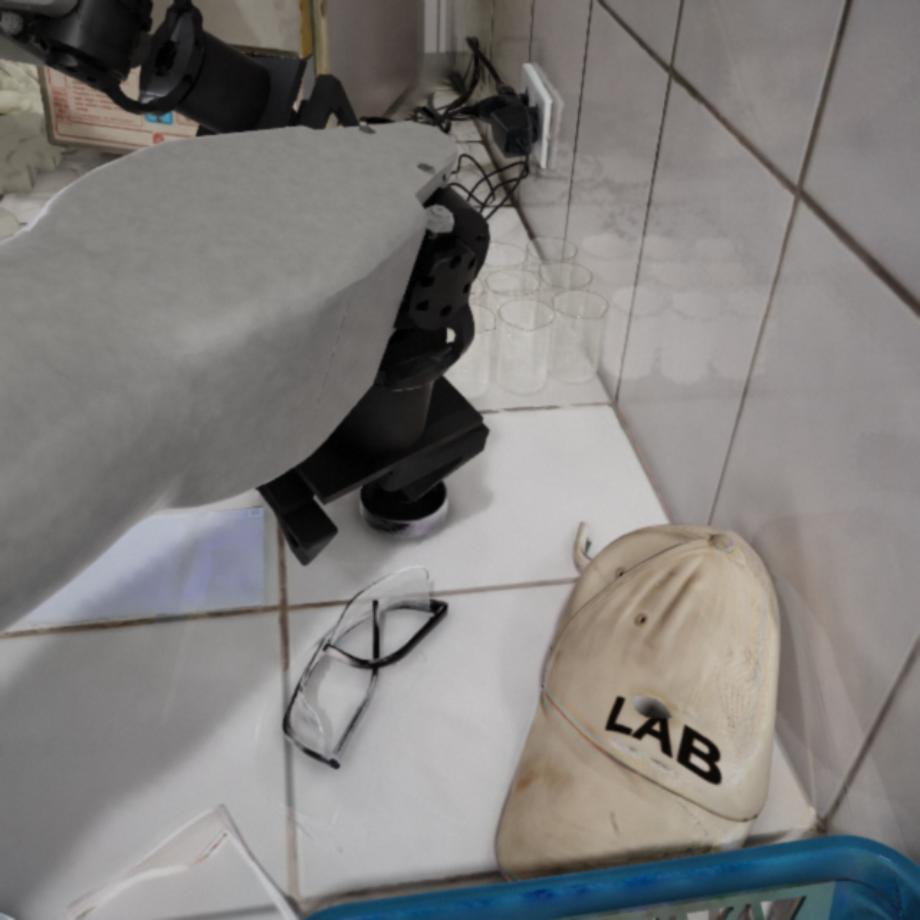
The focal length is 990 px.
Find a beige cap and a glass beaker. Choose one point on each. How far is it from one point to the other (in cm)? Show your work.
Beige cap: at (647, 674), depth ~ 50.7 cm
Glass beaker: at (564, 361), depth ~ 86.2 cm
Difference across the image ~ 19.6 cm
Depth difference = 86.2 - 50.7 = 35.5 cm
Distance = sqrt(difference across the image**2 + depth difference**2) = sqrt(19.6**2 + 35.5**2) = 40.6 cm
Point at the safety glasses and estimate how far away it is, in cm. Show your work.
Location: (414, 584)
Opposite edges: (298, 750), (426, 567)
Apparent size = sqrt((426 - 298)**2 + (750 - 567)**2) = 223 px
Actual size ~ 13.6 cm
Distance from the camera = focal length * actual size / apparent size = 990 * 13.6 / 223 = 60.4 cm
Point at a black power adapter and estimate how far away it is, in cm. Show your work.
Location: (518, 132)
Opposite edges: (491, 133), (539, 128)
Apparent size = sqrt((539 - 491)**2 + (133 - 128)**2) = 48 px
Actual size ~ 4.8 cm
Distance from the camera = focal length * actual size / apparent size = 990 * 4.8 / 48 = 99.0 cm
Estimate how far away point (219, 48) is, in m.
0.657
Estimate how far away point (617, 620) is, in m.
0.533
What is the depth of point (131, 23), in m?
0.611
